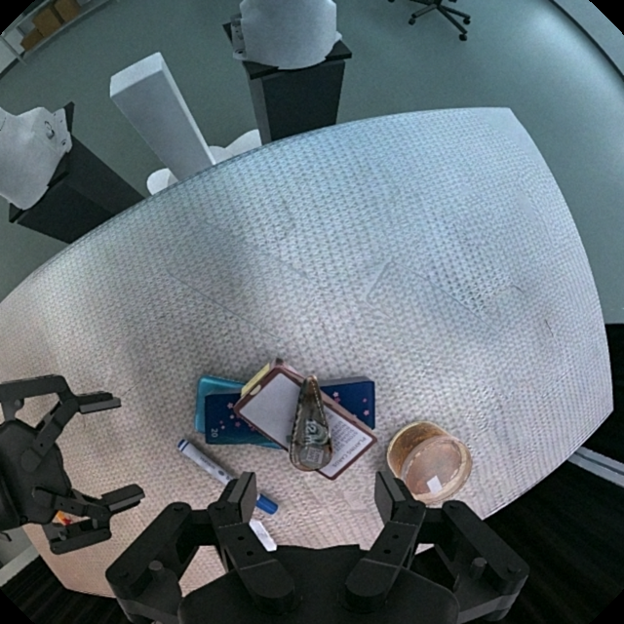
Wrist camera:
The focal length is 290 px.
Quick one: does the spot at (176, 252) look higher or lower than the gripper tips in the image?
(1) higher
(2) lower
1
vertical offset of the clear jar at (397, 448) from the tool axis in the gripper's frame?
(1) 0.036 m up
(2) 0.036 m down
2
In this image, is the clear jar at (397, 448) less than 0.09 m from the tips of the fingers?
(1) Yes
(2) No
2
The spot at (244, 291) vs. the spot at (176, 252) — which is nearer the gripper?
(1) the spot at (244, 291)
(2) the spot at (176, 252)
1
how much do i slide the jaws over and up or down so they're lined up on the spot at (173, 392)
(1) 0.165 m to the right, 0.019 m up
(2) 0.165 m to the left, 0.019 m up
2
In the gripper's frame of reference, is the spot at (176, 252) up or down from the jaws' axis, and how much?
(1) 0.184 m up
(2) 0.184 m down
1
